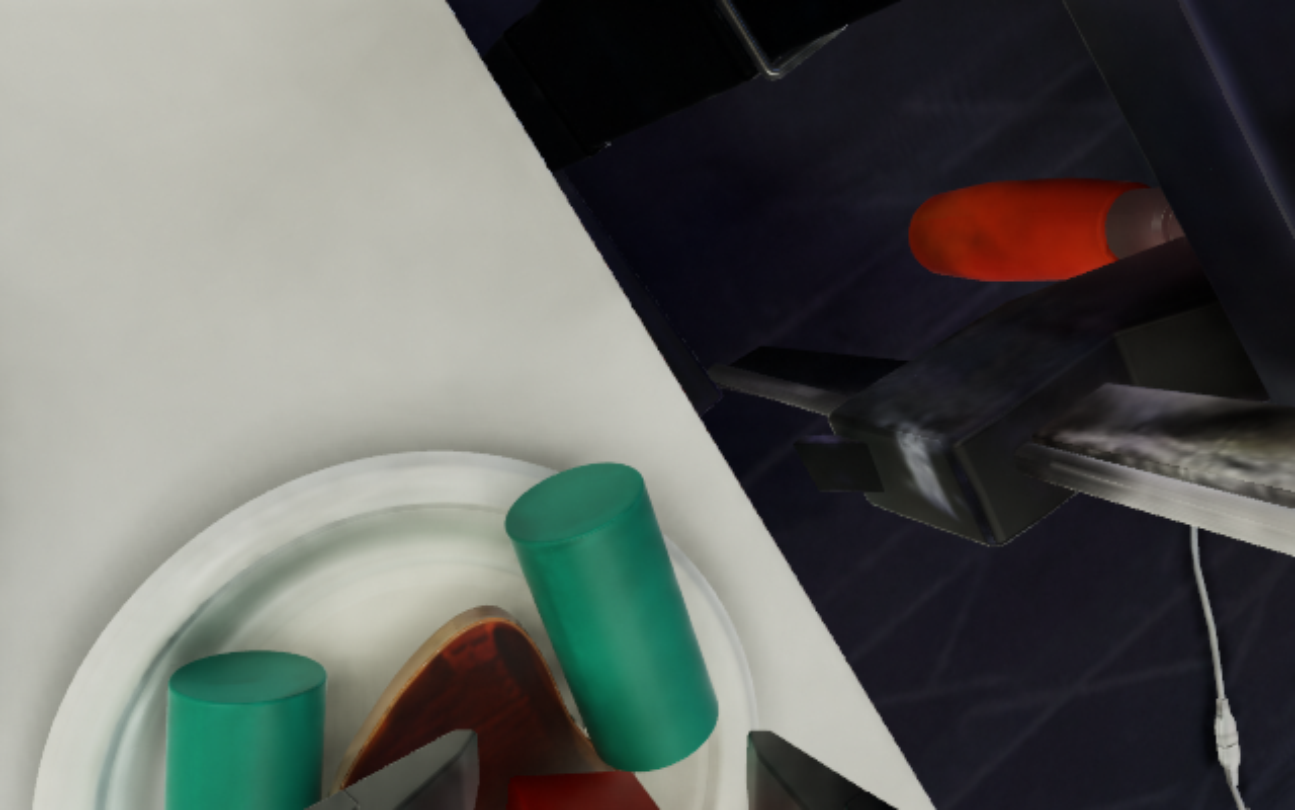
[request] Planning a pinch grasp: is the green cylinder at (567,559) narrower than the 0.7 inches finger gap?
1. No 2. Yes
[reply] 1
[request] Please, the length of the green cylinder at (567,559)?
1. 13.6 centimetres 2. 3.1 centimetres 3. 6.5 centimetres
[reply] 3
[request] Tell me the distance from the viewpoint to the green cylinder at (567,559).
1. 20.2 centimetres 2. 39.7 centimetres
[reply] 1
